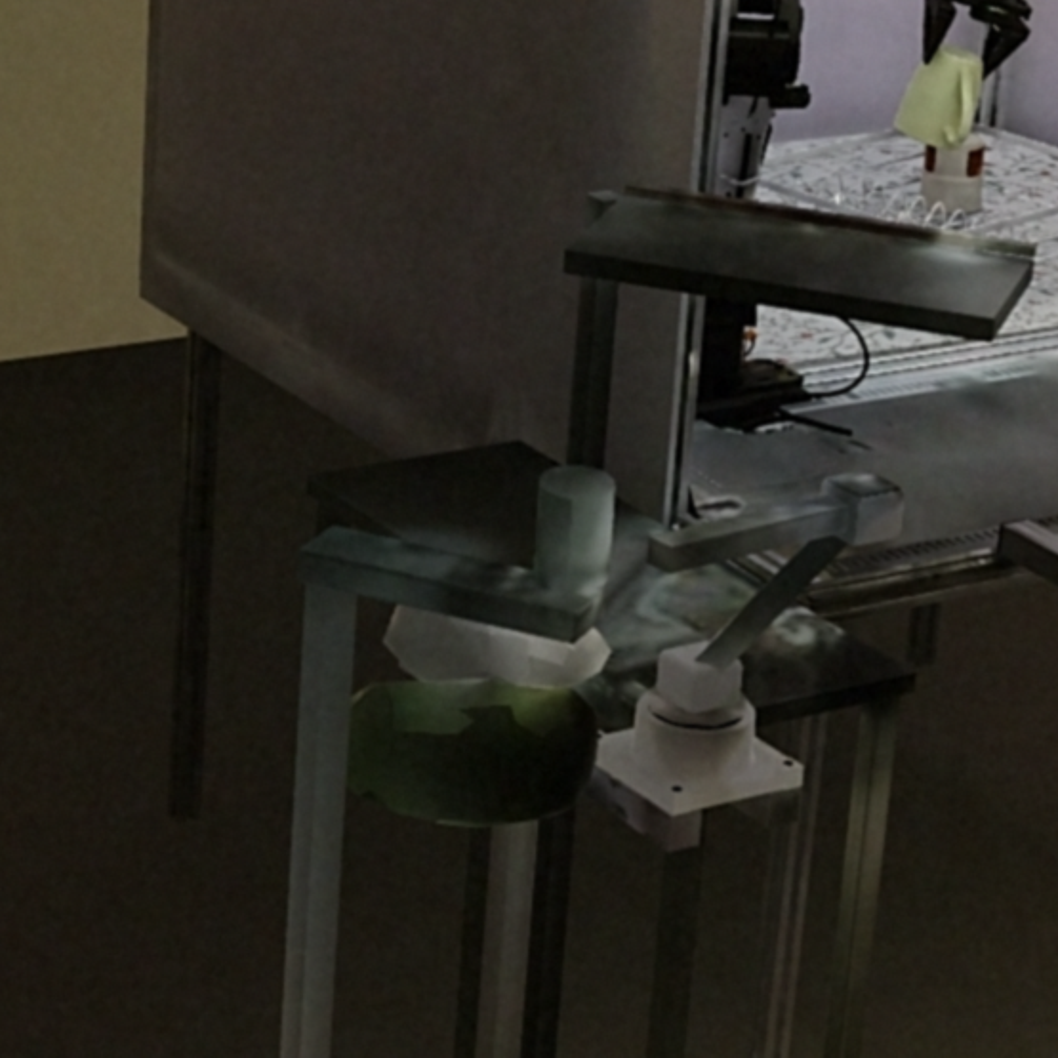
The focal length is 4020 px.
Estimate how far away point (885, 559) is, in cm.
372.2
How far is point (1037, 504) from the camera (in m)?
3.886
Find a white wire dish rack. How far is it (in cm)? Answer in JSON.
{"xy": [1001, 222], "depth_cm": 436.1}
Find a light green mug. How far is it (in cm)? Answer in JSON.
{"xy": [933, 115], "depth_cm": 451.9}
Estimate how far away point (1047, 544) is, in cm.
369.9
